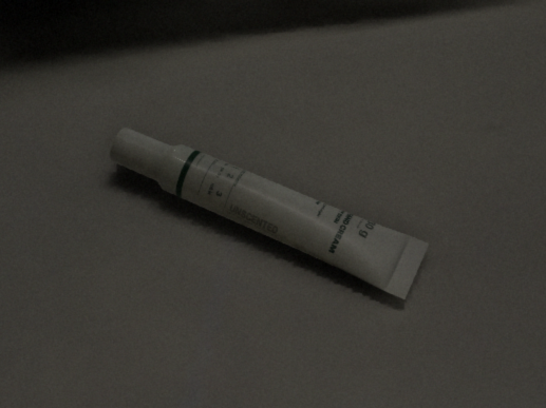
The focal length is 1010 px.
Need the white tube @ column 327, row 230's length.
about 10.9 centimetres
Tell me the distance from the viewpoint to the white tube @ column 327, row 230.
about 42.5 centimetres
